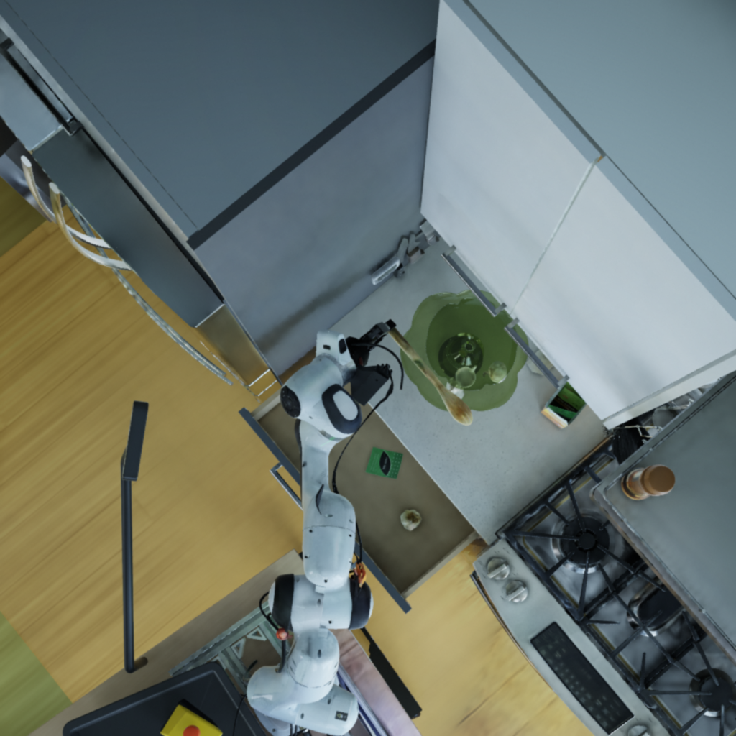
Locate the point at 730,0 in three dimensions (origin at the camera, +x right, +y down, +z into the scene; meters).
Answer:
(0.463, -0.470, 1.569)

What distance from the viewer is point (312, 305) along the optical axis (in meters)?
2.698

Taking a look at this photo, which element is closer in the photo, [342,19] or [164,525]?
[342,19]

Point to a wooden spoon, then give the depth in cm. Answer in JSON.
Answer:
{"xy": [451, 405], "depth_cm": 277.4}

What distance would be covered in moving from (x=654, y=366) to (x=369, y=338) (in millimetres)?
897

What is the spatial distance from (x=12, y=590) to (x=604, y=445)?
2011 mm

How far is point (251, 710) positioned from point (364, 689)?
0.294 metres

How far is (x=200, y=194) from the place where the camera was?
1.754m

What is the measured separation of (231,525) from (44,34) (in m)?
2.375

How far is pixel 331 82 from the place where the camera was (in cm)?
177.3

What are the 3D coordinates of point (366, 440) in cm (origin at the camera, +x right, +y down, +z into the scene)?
(-0.3, 19.3, 325.4)

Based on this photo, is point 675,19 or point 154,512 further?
point 154,512

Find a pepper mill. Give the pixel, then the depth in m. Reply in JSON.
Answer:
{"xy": [646, 484], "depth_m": 2.059}

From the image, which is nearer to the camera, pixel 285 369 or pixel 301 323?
pixel 301 323

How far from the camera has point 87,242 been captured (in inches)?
114.72

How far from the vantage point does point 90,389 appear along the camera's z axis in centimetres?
400.8

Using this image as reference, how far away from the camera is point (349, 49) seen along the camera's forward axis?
5.839 ft

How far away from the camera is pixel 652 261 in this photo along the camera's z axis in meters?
1.613

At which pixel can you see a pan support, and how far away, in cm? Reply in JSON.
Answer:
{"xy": [642, 696], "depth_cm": 293.5}

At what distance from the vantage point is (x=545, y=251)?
2.047 meters
